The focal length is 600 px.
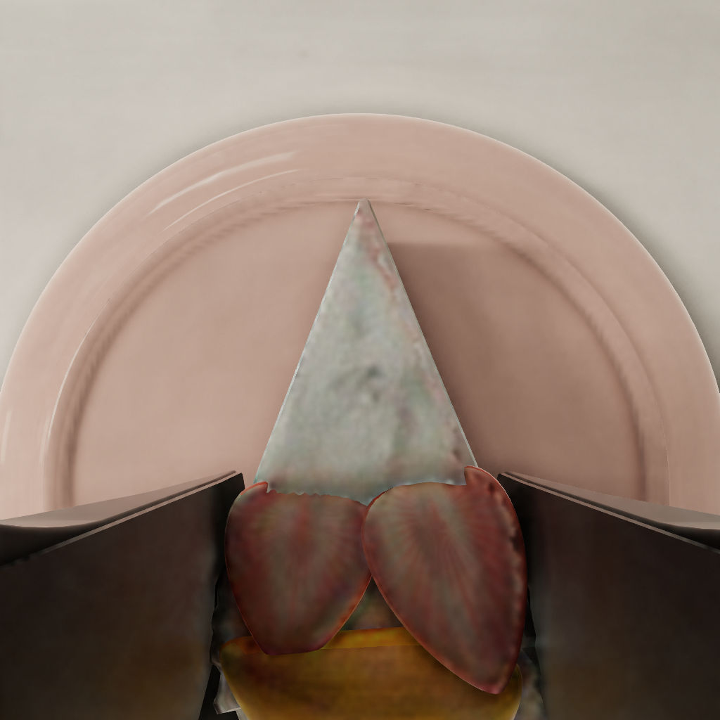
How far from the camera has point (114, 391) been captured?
146 millimetres

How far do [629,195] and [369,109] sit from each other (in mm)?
79

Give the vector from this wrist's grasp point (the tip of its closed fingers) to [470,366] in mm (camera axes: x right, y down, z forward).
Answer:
(25, -25, 18)

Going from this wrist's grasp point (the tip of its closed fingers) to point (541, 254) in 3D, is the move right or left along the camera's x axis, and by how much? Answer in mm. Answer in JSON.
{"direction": "right", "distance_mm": 41}

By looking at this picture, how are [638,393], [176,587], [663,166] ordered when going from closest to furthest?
1. [176,587]
2. [638,393]
3. [663,166]

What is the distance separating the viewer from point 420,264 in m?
0.145

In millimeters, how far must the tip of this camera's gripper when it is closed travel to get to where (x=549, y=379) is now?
52

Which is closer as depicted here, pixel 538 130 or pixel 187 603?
pixel 187 603

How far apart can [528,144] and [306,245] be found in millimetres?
75

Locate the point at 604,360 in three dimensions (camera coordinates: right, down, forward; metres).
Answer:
(0.058, 0.000, 0.143)

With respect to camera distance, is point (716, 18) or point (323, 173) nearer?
point (323, 173)

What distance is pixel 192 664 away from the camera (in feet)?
0.301

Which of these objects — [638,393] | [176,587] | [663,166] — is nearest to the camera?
[176,587]

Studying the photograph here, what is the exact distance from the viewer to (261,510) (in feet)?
0.322

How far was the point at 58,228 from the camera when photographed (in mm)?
176

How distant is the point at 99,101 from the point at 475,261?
4.78 inches

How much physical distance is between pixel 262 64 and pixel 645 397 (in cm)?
13.9

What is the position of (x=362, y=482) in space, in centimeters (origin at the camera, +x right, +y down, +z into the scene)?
(0.0, 2.0, 9.9)

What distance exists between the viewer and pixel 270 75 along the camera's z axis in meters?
0.177

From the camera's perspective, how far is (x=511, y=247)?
0.145 meters

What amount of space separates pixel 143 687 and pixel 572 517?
5.9 cm

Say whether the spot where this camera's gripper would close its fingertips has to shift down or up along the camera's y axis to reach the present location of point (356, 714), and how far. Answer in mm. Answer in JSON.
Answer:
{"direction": "down", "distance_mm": 26}

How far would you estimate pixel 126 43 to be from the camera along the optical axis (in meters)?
0.178

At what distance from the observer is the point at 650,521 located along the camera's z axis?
0.211 ft

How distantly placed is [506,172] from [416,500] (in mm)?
89

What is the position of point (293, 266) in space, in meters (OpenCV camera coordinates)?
(-0.016, -0.023, 0.146)
